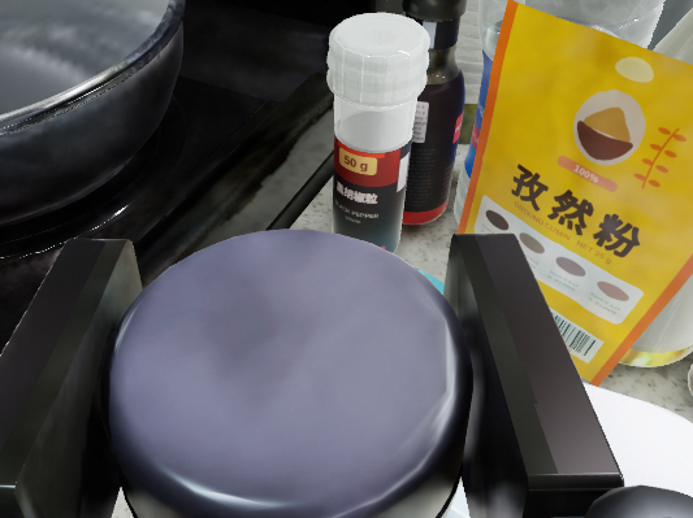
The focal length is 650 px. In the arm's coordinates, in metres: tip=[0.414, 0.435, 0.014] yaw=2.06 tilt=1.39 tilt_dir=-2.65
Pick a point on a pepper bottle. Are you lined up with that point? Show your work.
Pepper bottle: pixel (376, 159)
Spot straight below the gripper: (301, 457)
Offset right in the image ≈ 0.032 m
Offset up in the image ≈ 0.222 m
Image right, in the arm's axes = (cos(yaw), sin(yaw)) = (cos(2.06), sin(2.06)) = (-0.470, 0.883)
Image up, in the arm's axes = (-sin(yaw), cos(yaw)) = (-0.883, -0.470)
Move = offset right × image right + offset up × image up = 0.032 × (-0.470, 0.883) + 0.222 × (-0.883, -0.470) = (-0.211, -0.076) m
Target = tip + move = (0.414, 0.435) + (-0.211, -0.076) = (0.203, 0.359) m
Distance to move = √((-0.211)² + (-0.076)²) = 0.224 m
Lined up (within 0.02 m)? 0.224 ≥ 0.02, so no
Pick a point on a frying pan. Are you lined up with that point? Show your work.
Frying pan: pixel (31, 181)
Spot straight below the gripper: (301, 457)
Offset right in the image ≈ -0.130 m
Offset up in the image ≈ 0.183 m
Image right, in the arm's axes = (cos(yaw), sin(yaw)) = (cos(2.06), sin(2.06)) = (-0.470, 0.883)
Image up, in the arm's axes = (-sin(yaw), cos(yaw)) = (-0.883, -0.470)
Move = offset right × image right + offset up × image up = -0.130 × (-0.470, 0.883) + 0.183 × (-0.883, -0.470) = (-0.100, -0.201) m
Target = tip + move = (0.414, 0.435) + (-0.100, -0.201) = (0.314, 0.234) m
Distance to move = √((-0.100)² + (-0.201)²) = 0.225 m
Lined up (within 0.02 m)? 0.225 ≥ 0.02, so no
